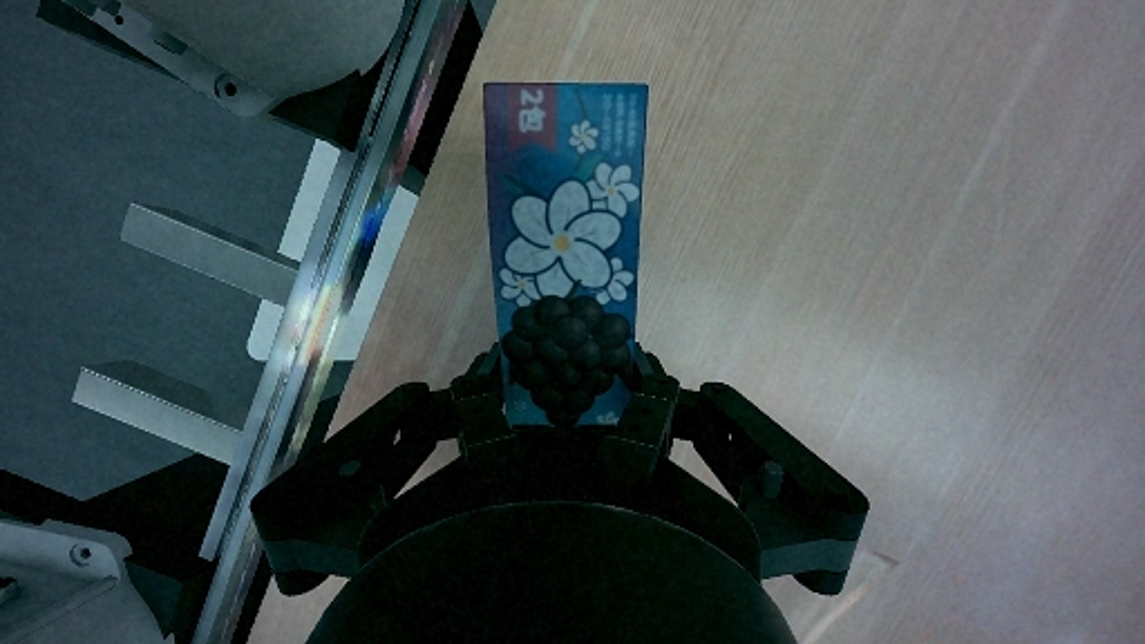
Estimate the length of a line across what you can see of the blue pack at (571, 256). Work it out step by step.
True span ~ 5.5 cm
Opposite edges: (490, 256), (639, 256)
Span in the image = 639 - 490 = 149 px
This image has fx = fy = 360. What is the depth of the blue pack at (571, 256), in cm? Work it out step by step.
Distance = focal length * true span / span in the image = 360 * 5.5 / 149 = 13.3 cm
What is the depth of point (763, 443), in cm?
9.7
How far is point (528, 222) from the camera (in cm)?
13.0
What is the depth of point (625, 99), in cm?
11.9
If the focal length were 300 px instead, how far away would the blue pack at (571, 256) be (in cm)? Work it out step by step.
Distance = focal length * true span / span in the image = 300 * 5.5 / 149 = 11.1 cm
